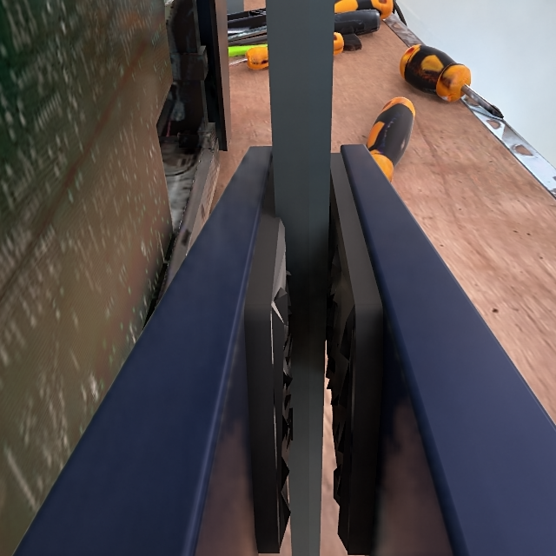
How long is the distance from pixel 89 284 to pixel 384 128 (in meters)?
0.247

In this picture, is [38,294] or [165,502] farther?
[38,294]

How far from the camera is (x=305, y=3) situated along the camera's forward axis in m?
0.046

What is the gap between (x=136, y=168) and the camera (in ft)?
0.732

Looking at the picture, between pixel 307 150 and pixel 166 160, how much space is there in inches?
11.74

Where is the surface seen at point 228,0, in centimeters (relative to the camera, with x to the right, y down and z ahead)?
(-5.2, -28.9, 61.2)

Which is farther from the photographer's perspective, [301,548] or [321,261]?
[301,548]

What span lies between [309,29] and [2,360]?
108mm

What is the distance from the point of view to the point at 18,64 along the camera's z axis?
13.1 centimetres

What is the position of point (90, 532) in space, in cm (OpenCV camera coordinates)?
(-0.8, 1.0, 2.4)

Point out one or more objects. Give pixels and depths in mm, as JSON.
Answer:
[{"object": "slim orange black screwdriver", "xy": [254, 62], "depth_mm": 496}]

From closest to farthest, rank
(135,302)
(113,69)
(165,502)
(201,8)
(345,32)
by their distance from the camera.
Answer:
1. (165,502)
2. (113,69)
3. (135,302)
4. (201,8)
5. (345,32)

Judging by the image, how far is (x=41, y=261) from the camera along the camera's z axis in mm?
144

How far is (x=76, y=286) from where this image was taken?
0.547 ft

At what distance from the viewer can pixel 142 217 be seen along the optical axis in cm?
23.3

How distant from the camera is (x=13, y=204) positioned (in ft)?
0.426

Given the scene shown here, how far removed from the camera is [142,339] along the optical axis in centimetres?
3.7

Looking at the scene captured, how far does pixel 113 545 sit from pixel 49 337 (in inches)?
5.41
